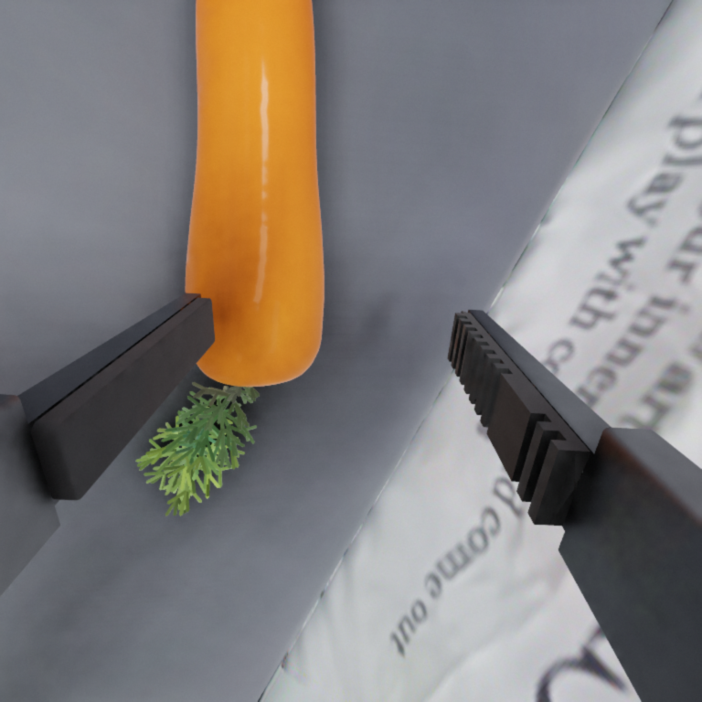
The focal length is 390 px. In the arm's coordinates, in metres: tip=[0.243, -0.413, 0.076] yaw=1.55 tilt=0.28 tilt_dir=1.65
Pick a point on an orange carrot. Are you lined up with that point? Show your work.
Orange carrot: pixel (266, 206)
Going straight down, the gripper lands at: (315, 301)
Error right in the image ≈ -0.015 m
Error up in the image ≈ 0.027 m
Image right, in the arm's axes = (cos(yaw), sin(yaw)) = (cos(1.55), sin(1.55)) = (0.021, 1.000)
Image up, in the arm's axes = (-sin(yaw), cos(yaw)) = (-1.000, 0.021)
Move = error right × image right + error up × image up = -0.015 × (0.021, 1.000) + 0.027 × (-1.000, 0.021) = (-0.027, -0.014) m
Goal = tip + move = (0.243, -0.413) + (-0.027, -0.014) = (0.216, -0.427) m
Length of the move = √((-0.027)² + (-0.014)²) = 0.030 m
Lined up (within 0.02 m)? 0.030 ≥ 0.02, so no
